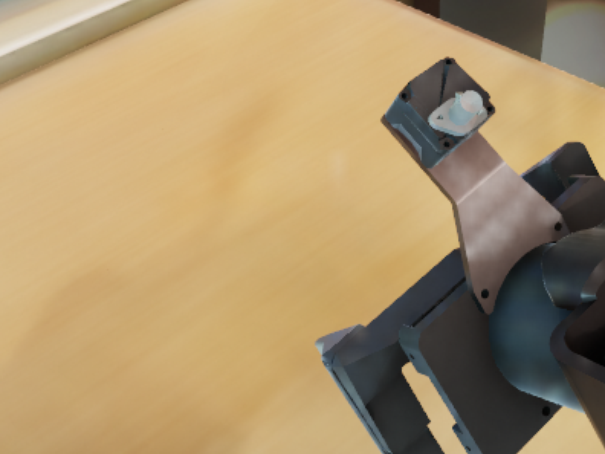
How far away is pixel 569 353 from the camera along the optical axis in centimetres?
24.7

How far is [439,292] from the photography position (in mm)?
309

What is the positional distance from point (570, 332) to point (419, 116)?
8.2 centimetres

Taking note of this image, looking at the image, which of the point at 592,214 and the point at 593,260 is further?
the point at 592,214

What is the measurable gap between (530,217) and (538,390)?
0.06 m

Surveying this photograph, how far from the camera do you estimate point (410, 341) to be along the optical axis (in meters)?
0.29

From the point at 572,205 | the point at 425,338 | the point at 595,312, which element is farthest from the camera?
the point at 572,205

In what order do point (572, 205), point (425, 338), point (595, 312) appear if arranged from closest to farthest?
point (595, 312), point (425, 338), point (572, 205)

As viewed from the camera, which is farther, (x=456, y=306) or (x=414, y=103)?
(x=456, y=306)

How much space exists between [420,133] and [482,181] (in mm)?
31

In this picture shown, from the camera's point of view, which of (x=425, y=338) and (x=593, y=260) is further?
(x=425, y=338)

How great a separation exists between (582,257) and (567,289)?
0.01m

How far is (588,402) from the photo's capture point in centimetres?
24.8

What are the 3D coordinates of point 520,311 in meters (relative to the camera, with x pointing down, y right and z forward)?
(0.029, 0.074, 0.289)

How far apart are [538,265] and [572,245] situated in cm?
1.8

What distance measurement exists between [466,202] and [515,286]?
3.5 centimetres

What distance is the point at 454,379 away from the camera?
298mm

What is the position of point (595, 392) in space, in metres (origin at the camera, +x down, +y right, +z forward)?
(0.047, 0.084, 0.241)

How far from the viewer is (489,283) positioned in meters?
0.30

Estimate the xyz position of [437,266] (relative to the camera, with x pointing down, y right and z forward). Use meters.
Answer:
(0.015, 0.052, 0.323)

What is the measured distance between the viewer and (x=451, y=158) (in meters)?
0.29

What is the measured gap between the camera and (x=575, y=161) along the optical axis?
353 mm

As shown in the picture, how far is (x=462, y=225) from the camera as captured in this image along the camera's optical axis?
0.955 feet
